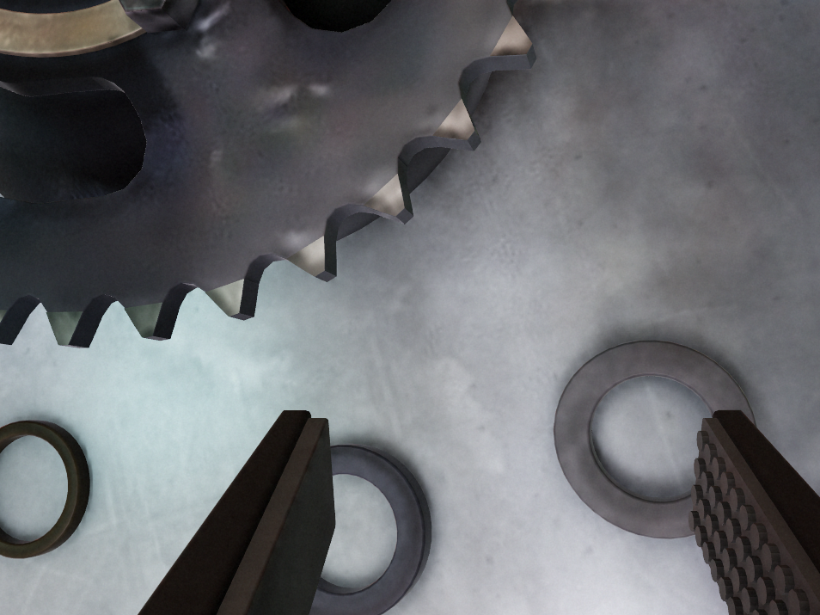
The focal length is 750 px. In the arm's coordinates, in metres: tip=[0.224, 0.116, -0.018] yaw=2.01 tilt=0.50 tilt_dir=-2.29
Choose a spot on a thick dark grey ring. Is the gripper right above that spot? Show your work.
Thick dark grey ring: pixel (408, 571)
Spot straight below the gripper: (546, 441)
Gap right in the picture ≈ -0.030 m
Gap up in the picture ≈ -0.029 m
Picture right, in the arm's axes = (cos(yaw), sin(yaw)) = (cos(2.01), sin(2.01)) = (-0.425, 0.905)
Picture up, in the arm's axes = (-sin(yaw), cos(yaw)) = (-0.905, -0.425)
Move = gap right × picture right + gap up × picture up = -0.030 × (-0.425, 0.905) + (-0.029) × (-0.905, -0.425) = (0.039, -0.015) m
Goal = tip + move = (0.224, 0.116) + (0.039, -0.015) = (0.263, 0.101) m
Distance to move = √(0.039² + (-0.015)²) = 0.042 m
Lined up (within 0.02 m)? 0.042 ≥ 0.02, so no
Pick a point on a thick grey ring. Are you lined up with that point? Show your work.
Thick grey ring: pixel (605, 497)
Spot straight below the gripper: (546, 441)
Gap right in the picture ≈ 0.015 m
Gap up in the picture ≈ -0.011 m
Picture right, in the arm's axes = (cos(yaw), sin(yaw)) = (cos(2.01), sin(2.01)) = (-0.425, 0.905)
Picture up, in the arm's axes = (-sin(yaw), cos(yaw)) = (-0.905, -0.425)
Move = gap right × picture right + gap up × picture up = 0.015 × (-0.425, 0.905) + (-0.011) × (-0.905, -0.425) = (0.004, 0.018) m
Goal = tip + move = (0.224, 0.116) + (0.004, 0.018) = (0.228, 0.134) m
Distance to move = √(0.004² + 0.018²) = 0.018 m
Lined up (within 0.02 m)? 0.018 < 0.02, so yes
